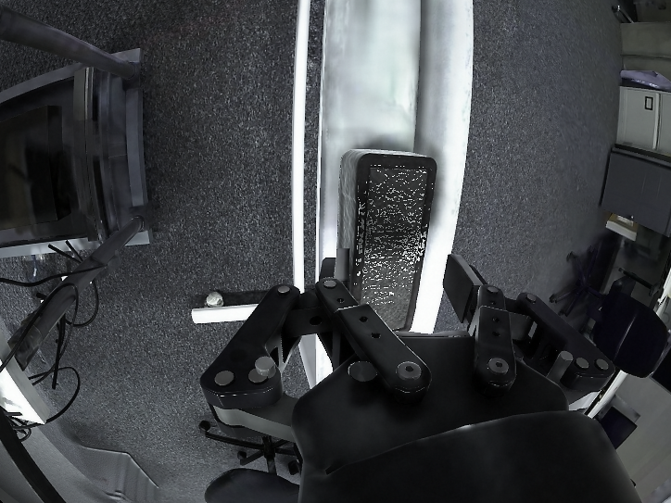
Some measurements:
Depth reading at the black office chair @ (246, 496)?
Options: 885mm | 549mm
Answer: 885mm
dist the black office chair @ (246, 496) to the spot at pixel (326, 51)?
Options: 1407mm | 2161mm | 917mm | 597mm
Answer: 1407mm
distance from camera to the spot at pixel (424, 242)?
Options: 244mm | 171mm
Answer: 171mm
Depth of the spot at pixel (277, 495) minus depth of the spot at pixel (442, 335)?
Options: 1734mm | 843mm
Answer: 843mm
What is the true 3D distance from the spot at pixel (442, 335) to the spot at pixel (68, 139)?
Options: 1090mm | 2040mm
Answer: 1090mm
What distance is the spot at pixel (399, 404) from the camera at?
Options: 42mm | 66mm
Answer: 66mm
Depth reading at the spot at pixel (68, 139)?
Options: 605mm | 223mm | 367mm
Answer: 605mm
